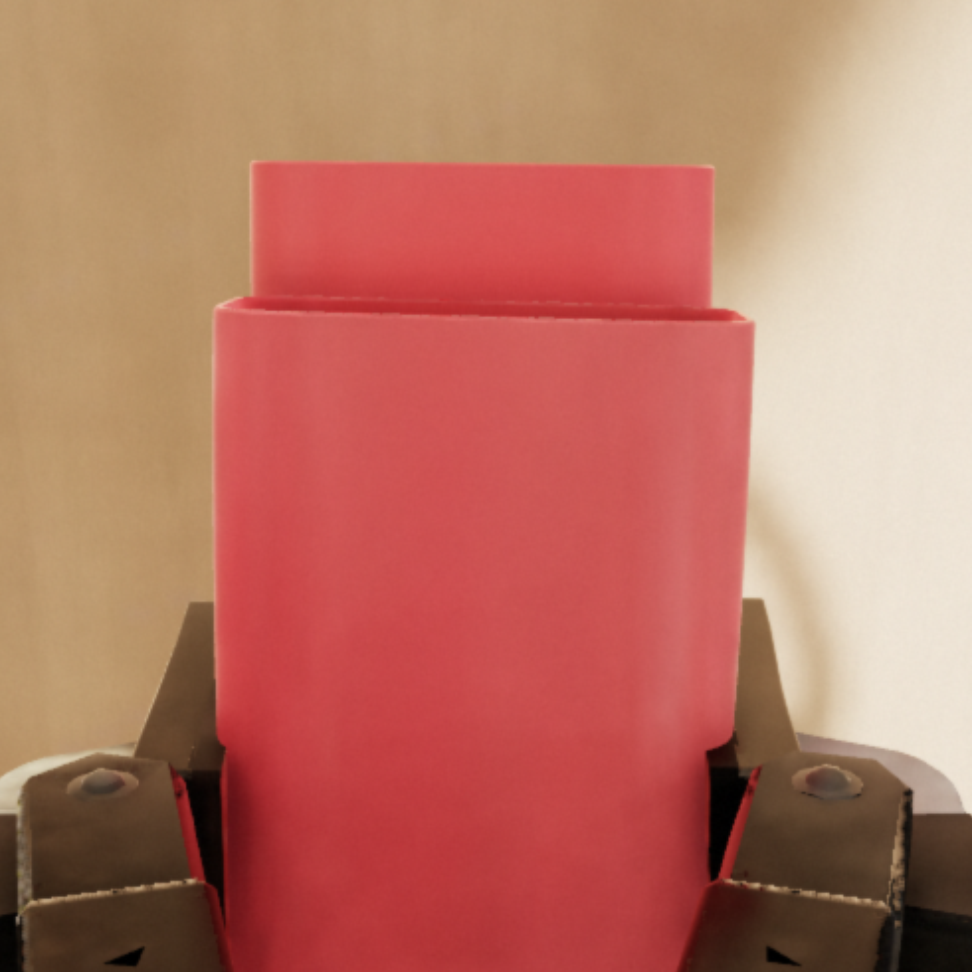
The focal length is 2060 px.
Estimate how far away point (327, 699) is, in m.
0.157
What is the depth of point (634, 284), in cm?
17.4
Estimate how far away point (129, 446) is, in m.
0.300
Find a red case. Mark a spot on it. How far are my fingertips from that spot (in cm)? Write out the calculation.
Where the fingertips would meet: pixel (481, 691), depth ≈ 19.5 cm
Red case: pixel (420, 206), depth ≈ 17.3 cm
Ahead = object depth − fingertip depth = 17.3 − 19.5 = -2.2 cm
Right of the fingertips ≈ -0.5 cm
Down from the fingertips ≈ -4.3 cm
Straight-line distance = √(ahead² + right² + down²) = √((-2.2)² + (-0.5)² + (-4.3)²) = 4.9 cm
